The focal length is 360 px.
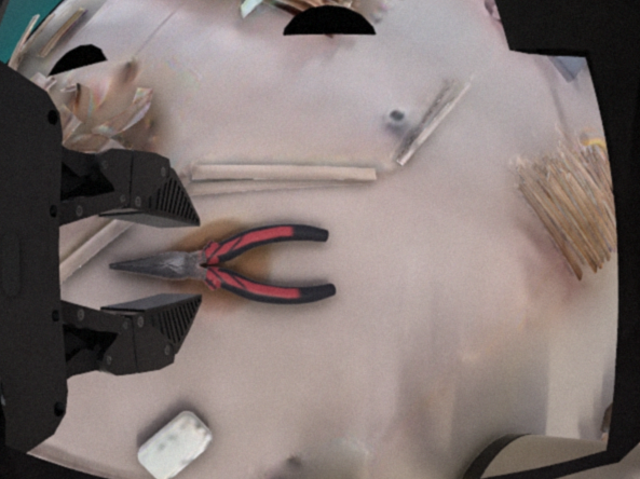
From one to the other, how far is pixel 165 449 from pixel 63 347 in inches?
6.18

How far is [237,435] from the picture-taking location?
0.216 meters

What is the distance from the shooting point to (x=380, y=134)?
0.342m

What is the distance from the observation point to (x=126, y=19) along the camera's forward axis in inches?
10.57

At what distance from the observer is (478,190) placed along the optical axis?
1.244 ft

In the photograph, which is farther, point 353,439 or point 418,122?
point 418,122

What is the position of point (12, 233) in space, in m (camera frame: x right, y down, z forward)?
(-0.063, -0.001, 0.054)

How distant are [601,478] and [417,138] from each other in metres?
0.343

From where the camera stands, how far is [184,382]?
0.213 metres

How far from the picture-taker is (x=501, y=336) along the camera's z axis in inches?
13.09

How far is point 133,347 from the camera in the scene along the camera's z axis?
12.2 cm

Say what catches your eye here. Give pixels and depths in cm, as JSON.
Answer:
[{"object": "white small block", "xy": [181, 438], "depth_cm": 18.6}]

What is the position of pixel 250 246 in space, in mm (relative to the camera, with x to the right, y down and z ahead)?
(-48, 5, 247)

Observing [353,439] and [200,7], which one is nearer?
[353,439]

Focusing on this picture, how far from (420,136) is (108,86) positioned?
0.967ft

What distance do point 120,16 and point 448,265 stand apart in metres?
0.411

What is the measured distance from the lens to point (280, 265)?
264 mm

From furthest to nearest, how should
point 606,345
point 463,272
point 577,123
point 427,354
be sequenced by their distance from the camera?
point 577,123 > point 606,345 > point 463,272 > point 427,354
